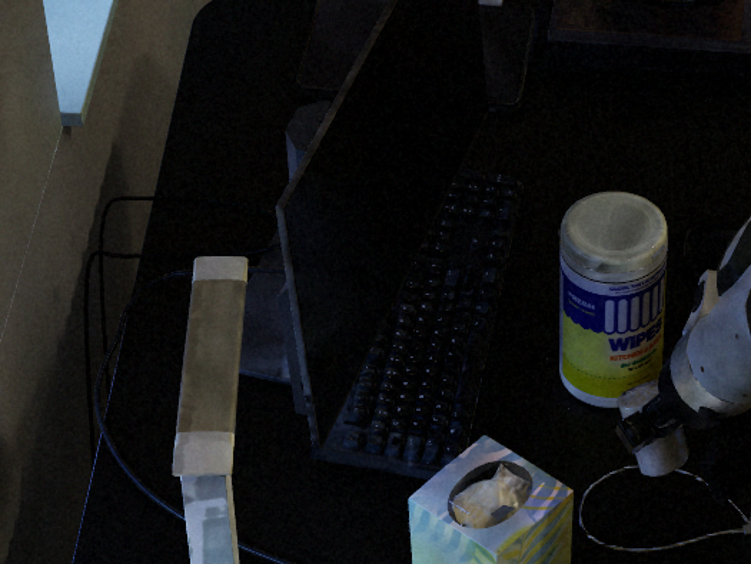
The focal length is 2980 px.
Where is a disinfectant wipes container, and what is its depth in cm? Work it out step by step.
Pixel: (608, 265)
Edge pixels: (612, 191), (612, 407)
Size in pixels = 407 − 191 = 216 px
Real size ≈ 23.0 cm
Depth = focal length × real size ÷ size in pixels = 2980 × 23.0 ÷ 216 = 317.3 cm
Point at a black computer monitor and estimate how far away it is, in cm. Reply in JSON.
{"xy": [303, 335], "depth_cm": 280.6}
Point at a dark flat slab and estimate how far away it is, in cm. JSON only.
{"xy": [541, 25], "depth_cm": 347.4}
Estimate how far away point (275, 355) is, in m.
3.123
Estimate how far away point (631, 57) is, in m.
3.402
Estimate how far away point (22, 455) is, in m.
3.246
